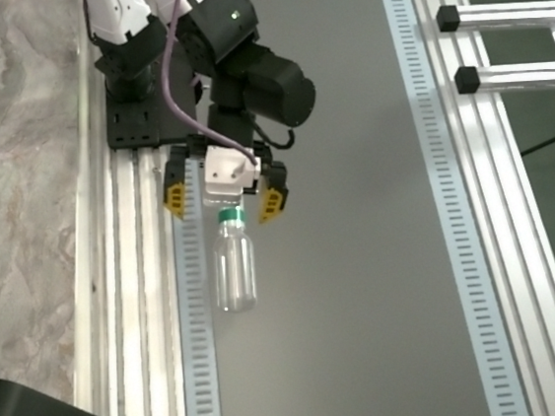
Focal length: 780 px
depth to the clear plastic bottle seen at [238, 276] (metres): 0.96
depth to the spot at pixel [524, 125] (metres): 2.13
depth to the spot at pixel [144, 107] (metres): 1.09
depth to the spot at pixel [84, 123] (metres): 1.13
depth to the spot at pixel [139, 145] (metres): 1.07
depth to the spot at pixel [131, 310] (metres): 0.99
